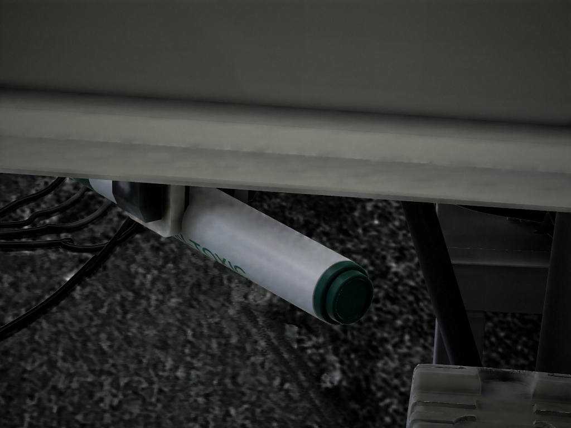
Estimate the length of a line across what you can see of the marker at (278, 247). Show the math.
Actual span ≈ 1.7 cm
Endpoints: (259, 284), (289, 227)
Span in the image = sqrt((289 - 259)^2 + (284 - 227)^2) = 64 px
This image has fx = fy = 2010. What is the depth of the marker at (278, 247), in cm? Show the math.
Distance = focal length * actual span / span in the image = 2010 * 1.7 / 64 = 53.4 cm
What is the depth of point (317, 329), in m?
1.575
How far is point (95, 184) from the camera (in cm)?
57.5
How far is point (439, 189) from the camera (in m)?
0.408
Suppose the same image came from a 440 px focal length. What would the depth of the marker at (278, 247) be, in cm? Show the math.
Distance = focal length * actual span / span in the image = 440 * 1.7 / 64 = 11.7 cm
